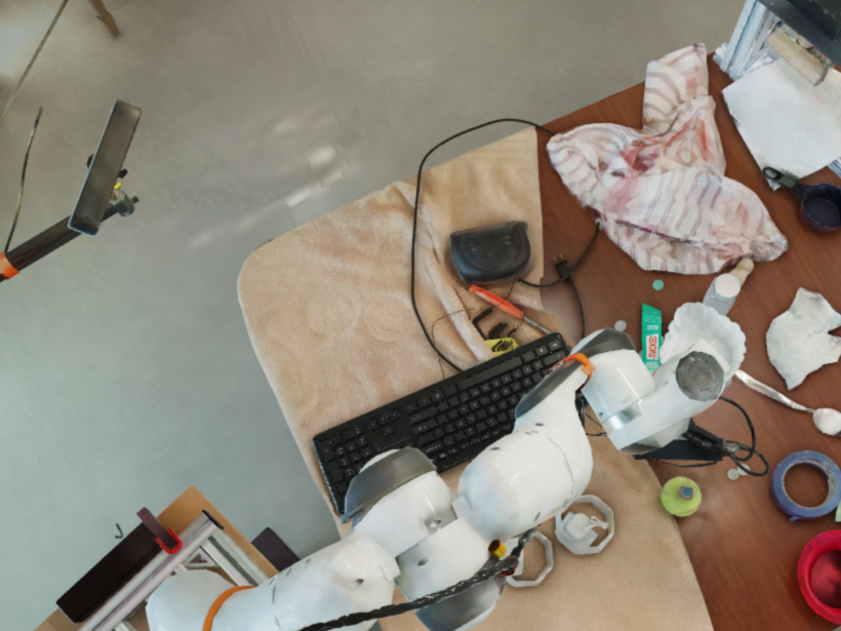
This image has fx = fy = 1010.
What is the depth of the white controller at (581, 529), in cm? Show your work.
True size ≈ 9.4 cm
Edges: (565, 546), (606, 504)
Size in pixels = √((606 − 565)² + (546 − 504)²) = 59 px
Distance = focal length × true size ÷ size in pixels = 1010 × 9.4 ÷ 59 = 160.9 cm
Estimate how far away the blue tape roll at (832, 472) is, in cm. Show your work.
True size ≈ 11.6 cm
Edges: (775, 500), (839, 468)
Size in pixels = √((839 − 775)² + (500 − 468)²) = 72 px
Distance = focal length × true size ÷ size in pixels = 1010 × 11.6 ÷ 72 = 162.7 cm
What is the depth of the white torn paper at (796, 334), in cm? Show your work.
True size ≈ 12.1 cm
Edges: (776, 318), (831, 363)
Size in pixels = √((831 − 776)² + (363 − 318)²) = 71 px
Distance = focal length × true size ÷ size in pixels = 1010 × 12.1 ÷ 71 = 172.1 cm
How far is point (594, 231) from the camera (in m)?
1.80
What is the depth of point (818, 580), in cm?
162.8
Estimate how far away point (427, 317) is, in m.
1.73
